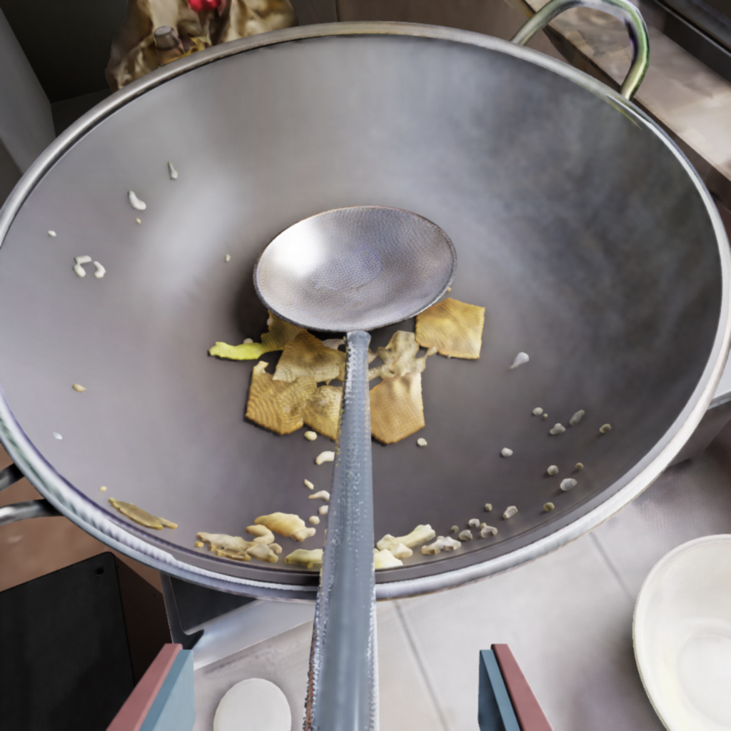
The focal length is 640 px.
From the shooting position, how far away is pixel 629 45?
0.51 metres

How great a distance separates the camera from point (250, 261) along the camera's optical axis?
1.418ft

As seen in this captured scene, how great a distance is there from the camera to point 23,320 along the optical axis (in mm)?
313

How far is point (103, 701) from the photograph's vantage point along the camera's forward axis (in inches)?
27.13

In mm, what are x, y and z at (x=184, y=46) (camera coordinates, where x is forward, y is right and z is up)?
(1071, -304, 537)

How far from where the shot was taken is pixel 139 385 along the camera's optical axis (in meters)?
0.36

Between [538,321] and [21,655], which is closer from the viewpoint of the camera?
[538,321]

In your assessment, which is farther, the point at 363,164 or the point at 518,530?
the point at 363,164

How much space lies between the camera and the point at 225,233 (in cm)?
43.2

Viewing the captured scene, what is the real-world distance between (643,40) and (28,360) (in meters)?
0.38

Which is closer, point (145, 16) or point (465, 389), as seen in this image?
point (465, 389)

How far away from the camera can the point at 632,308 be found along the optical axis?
33.6 cm

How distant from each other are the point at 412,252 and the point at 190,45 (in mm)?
868

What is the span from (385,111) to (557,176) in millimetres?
125

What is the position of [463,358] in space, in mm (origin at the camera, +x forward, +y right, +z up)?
(384, 59, 4)

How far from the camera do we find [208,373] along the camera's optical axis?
38.4 centimetres

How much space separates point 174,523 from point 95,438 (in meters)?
0.07
